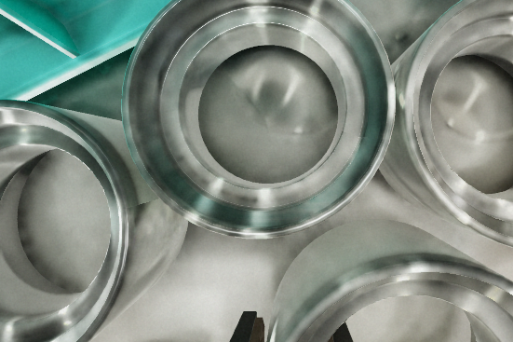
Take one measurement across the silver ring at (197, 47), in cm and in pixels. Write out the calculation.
Physical span ≈ 7.4 cm
Edges: (121, 103), (395, 103)
Span in the image = 395 - 121 = 274 px
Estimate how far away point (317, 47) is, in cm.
8.5
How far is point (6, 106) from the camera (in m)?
0.071
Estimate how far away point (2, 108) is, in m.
0.073
